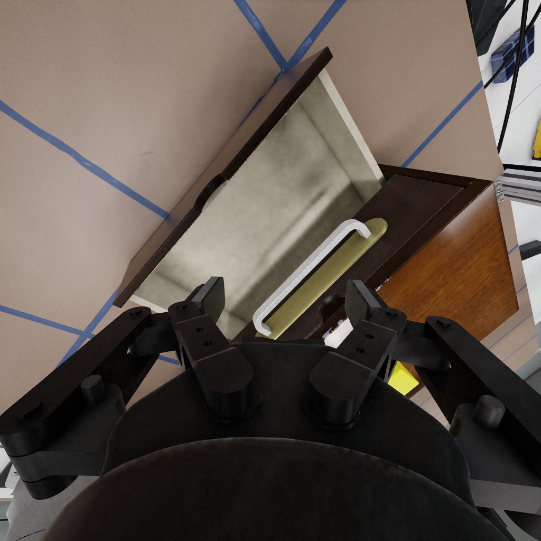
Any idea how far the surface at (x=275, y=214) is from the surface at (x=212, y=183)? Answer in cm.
13.8 cm
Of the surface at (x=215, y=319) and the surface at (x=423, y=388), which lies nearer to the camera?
the surface at (x=215, y=319)
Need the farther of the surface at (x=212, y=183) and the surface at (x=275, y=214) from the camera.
the surface at (x=275, y=214)
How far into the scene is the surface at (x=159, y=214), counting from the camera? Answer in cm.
32.4 cm
